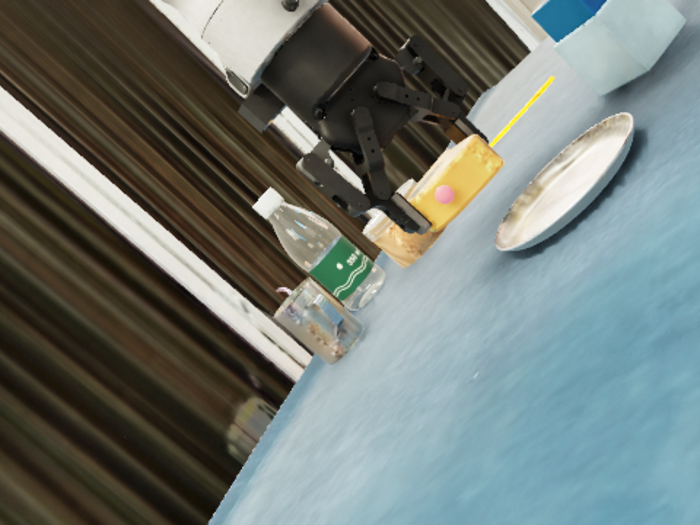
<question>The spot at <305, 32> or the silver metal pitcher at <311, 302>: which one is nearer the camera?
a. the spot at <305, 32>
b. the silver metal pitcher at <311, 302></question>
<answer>a</answer>
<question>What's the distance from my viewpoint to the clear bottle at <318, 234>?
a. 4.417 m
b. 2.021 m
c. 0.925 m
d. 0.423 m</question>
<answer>c</answer>
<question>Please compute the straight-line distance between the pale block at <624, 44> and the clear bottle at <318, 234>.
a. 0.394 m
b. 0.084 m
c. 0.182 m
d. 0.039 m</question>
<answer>a</answer>
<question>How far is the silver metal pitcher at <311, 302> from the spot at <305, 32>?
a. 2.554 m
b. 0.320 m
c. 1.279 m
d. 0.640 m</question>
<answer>b</answer>
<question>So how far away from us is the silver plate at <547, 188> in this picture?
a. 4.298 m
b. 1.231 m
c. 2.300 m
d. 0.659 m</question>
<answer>d</answer>
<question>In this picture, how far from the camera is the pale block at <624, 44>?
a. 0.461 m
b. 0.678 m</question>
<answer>b</answer>
